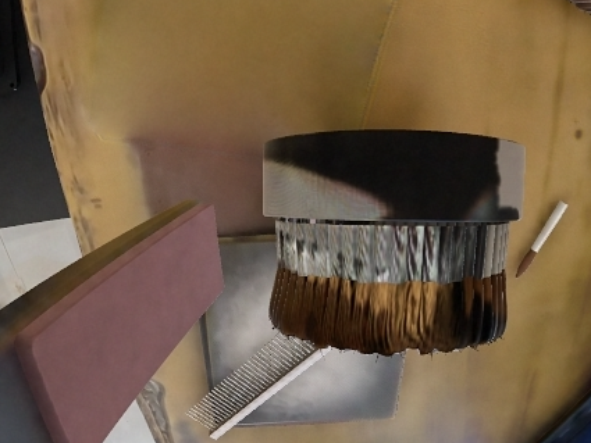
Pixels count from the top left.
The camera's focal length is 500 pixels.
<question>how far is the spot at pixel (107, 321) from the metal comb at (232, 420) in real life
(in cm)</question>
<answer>19.6 cm</answer>
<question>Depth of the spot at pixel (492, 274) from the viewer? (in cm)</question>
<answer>13.9 cm</answer>
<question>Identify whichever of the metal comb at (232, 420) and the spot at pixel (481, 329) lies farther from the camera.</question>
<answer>the metal comb at (232, 420)</answer>
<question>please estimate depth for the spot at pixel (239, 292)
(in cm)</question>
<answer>22.3 cm</answer>
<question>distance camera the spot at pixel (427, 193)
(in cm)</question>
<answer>12.3 cm</answer>
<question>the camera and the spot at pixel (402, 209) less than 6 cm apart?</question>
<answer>no</answer>
